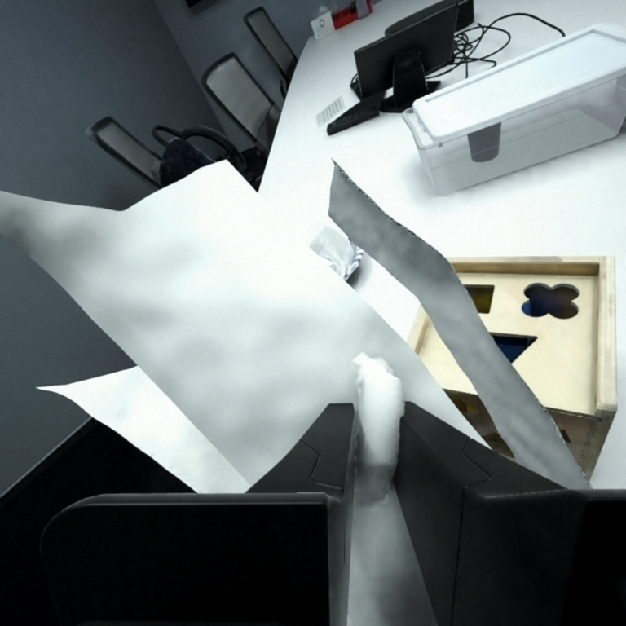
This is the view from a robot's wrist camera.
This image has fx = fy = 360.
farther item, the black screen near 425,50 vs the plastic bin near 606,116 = black screen
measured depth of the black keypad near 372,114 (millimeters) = 1057
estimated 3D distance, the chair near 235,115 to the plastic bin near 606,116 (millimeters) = 1601
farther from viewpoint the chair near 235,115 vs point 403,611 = chair near 235,115
